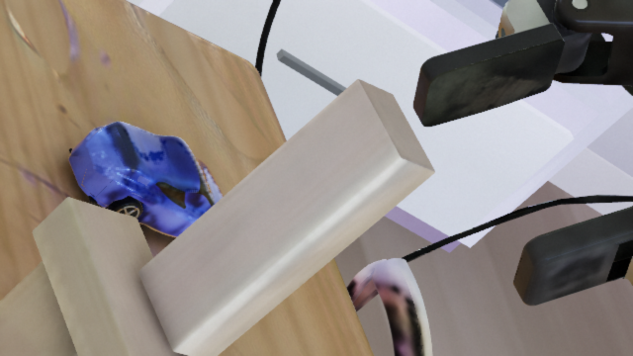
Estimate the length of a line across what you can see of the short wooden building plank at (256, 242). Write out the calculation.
Real size ≈ 7.8 cm
Edge pixels: (161, 323), (406, 117)
Size in the image = √((406 - 161)² + (323 - 117)²) = 320 px
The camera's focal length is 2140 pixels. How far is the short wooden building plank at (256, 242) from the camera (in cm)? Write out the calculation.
Distance from the camera = focal length · real size / size in the image = 2140 · 7.8 / 320 = 52.2 cm
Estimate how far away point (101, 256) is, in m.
0.517
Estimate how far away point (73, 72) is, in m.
0.775
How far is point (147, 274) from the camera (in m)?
0.521
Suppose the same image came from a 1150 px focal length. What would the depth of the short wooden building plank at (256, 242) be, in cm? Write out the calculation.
Distance from the camera = focal length · real size / size in the image = 1150 · 7.8 / 320 = 28.0 cm
